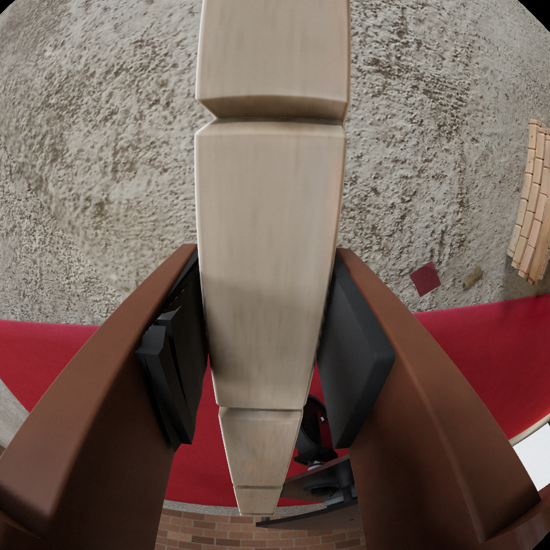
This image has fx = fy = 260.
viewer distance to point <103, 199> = 44.5 centimetres
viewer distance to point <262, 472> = 8.8 centimetres
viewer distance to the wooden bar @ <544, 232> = 40.3 centimetres
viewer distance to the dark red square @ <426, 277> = 55.4 centimetres
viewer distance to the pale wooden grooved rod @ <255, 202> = 4.1 centimetres
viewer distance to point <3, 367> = 71.0 centimetres
